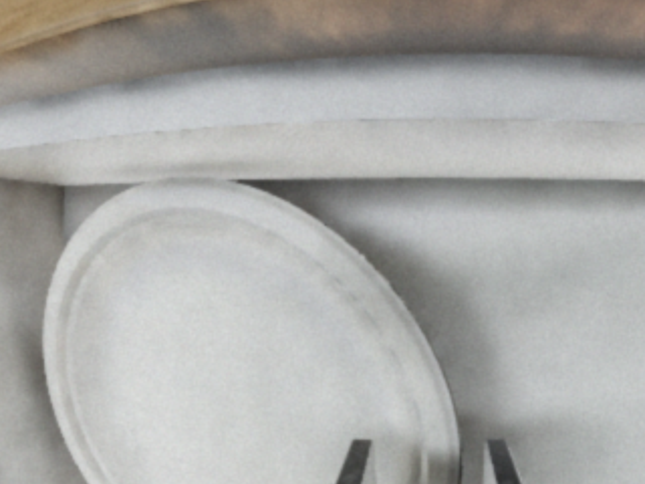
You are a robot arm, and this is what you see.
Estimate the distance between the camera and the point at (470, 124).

It's about 81mm away.

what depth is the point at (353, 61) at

About 83mm from the camera.

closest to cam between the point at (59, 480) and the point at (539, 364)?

It looks like the point at (539, 364) is nearer.

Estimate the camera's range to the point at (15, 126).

About 110mm.

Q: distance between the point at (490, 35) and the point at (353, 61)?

26mm

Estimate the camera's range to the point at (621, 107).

It's about 69mm away.

